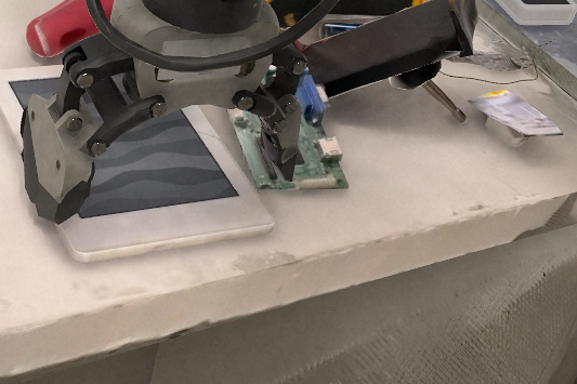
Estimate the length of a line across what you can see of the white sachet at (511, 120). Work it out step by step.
Real size ≈ 2.9 cm
Endpoints: (498, 139), (526, 101)
Apparent size = √((526 − 498)² + (139 − 101)²) = 47 px
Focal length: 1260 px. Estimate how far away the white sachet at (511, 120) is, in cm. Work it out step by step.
Distance = focal length × real size ÷ apparent size = 1260 × 2.9 ÷ 47 = 77.7 cm
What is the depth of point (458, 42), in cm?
71.9
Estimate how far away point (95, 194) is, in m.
0.65
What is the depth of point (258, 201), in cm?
67.1
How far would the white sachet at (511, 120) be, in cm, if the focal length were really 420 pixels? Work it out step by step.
Distance = focal length × real size ÷ apparent size = 420 × 2.9 ÷ 47 = 25.9 cm
